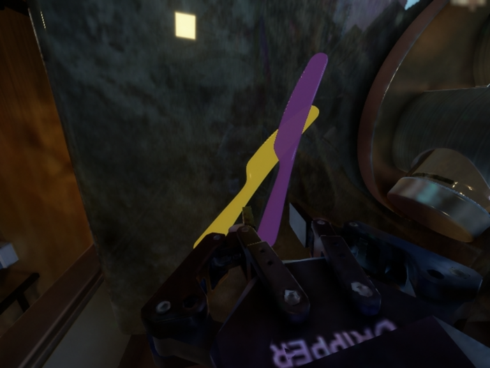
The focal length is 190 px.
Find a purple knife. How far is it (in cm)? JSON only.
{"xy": [314, 75], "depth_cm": 13.3}
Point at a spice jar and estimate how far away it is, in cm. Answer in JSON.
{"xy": [448, 179], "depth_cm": 9.8}
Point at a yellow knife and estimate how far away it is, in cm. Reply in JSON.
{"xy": [262, 161], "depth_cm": 16.1}
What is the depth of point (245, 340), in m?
0.061
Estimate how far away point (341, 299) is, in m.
0.071
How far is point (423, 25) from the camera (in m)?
0.114
